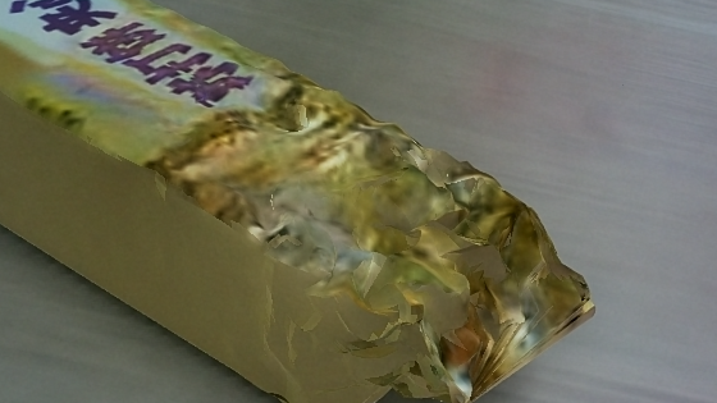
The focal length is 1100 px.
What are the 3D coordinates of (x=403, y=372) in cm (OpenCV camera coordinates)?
(0.9, 3.5, 22.5)

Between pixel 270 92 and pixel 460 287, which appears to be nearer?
pixel 460 287

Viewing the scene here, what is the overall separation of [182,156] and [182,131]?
1.0cm

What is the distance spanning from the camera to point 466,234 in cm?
24.2

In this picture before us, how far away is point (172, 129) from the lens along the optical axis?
0.817 ft

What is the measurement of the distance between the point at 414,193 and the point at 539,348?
0.044 metres

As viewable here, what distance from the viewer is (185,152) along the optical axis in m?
0.243

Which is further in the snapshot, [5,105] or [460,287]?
[5,105]

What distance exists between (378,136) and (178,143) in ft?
0.151

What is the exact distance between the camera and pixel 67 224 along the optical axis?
0.263 m

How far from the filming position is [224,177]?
239mm

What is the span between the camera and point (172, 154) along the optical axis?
241mm

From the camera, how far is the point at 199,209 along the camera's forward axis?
0.232 m

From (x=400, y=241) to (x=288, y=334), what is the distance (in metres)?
0.032

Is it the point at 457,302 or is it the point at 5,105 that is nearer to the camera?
the point at 457,302

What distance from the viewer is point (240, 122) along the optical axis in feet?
0.839

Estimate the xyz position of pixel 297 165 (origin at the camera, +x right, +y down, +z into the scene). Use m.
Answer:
(-0.014, -0.008, 0.245)
